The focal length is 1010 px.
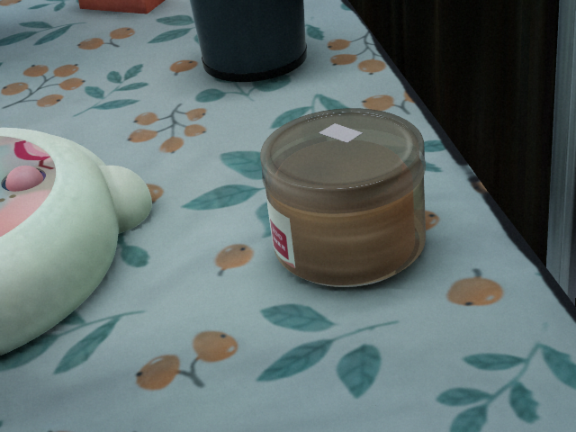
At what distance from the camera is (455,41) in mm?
1247

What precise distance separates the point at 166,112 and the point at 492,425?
1.224 ft

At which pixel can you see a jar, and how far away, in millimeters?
[331,249], 510 millimeters

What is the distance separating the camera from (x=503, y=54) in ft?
3.984

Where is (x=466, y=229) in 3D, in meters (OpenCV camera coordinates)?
(0.099, 0.007, 0.558)

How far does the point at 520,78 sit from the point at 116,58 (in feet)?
1.914

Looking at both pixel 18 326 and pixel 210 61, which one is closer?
pixel 18 326

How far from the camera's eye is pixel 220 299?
1.740 ft

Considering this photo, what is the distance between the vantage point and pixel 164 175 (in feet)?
2.118

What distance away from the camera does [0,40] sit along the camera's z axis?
34.13 inches

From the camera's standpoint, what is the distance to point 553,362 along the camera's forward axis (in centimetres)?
46.2

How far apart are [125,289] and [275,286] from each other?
82mm

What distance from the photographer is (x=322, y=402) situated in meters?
0.460

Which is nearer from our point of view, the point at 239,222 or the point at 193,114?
the point at 239,222

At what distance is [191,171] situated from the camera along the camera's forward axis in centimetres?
64.7

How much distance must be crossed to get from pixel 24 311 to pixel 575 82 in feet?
2.705

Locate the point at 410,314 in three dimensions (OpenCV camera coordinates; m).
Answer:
(0.061, 0.049, 0.503)

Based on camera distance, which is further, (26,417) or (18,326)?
(18,326)
